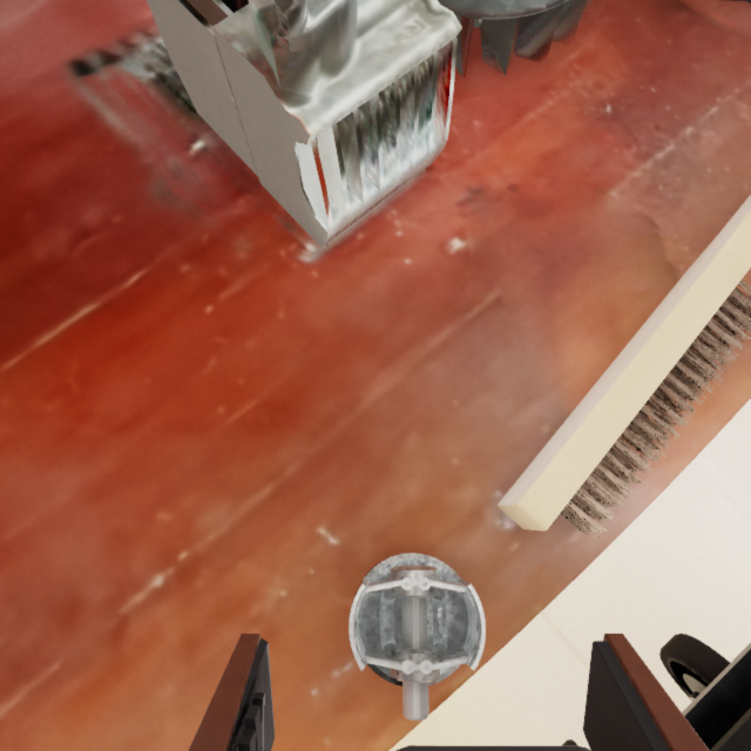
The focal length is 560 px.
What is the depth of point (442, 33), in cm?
20.9
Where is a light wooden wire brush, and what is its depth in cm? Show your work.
Location: (589, 439)
Endpoints: (622, 350), (694, 409)
Span in pixels = sqrt((694 - 622)^2 + (409 - 350)^2) = 93 px
Real span ≈ 4.0 cm
Distance = focal length * real span / span in pixels = 560 * 4.0 / 93 = 24.1 cm
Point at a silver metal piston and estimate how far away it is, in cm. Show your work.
Location: (411, 621)
Endpoints: (365, 576), (456, 669)
Span in pixels = sqrt((456 - 365)^2 + (669 - 576)^2) = 130 px
Real span ≈ 4.8 cm
Distance = focal length * real span / span in pixels = 560 * 4.8 / 130 = 20.7 cm
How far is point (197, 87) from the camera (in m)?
0.26
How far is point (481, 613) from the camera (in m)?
0.20
